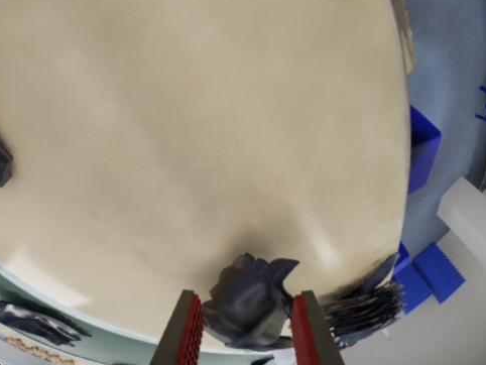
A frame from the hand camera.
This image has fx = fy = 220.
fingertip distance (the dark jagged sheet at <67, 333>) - 33.3 cm
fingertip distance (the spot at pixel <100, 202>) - 8.5 cm
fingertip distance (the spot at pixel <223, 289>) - 3.6 cm
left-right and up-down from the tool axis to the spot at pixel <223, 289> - left by 1.4 cm, then down by 1.6 cm
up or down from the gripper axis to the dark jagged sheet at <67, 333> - down
